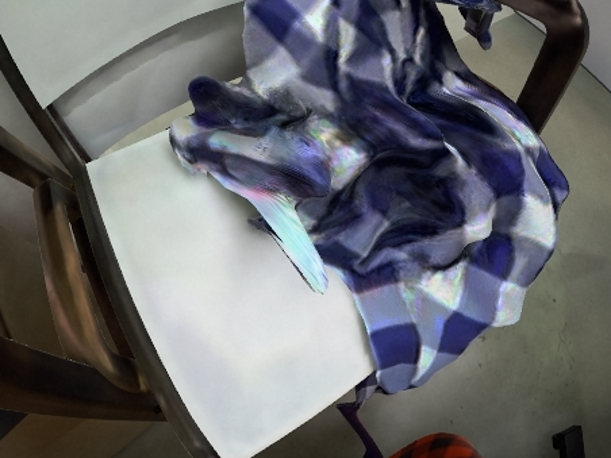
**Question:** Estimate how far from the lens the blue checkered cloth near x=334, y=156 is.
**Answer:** approximately 305 mm

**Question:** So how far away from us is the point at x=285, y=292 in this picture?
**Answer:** approximately 335 mm

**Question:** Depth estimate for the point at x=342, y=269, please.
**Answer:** approximately 339 mm

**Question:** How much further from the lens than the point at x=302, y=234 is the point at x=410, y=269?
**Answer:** approximately 62 mm

